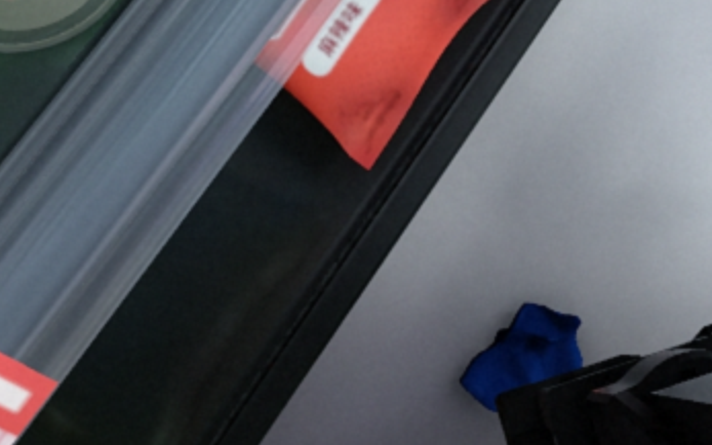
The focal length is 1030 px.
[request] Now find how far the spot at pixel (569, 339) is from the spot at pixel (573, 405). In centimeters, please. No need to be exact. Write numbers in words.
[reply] Eighteen centimetres.
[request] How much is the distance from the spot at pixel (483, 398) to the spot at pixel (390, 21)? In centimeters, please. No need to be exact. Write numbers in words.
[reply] Twenty-four centimetres.
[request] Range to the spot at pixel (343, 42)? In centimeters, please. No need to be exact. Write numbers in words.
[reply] Fifty-four centimetres.
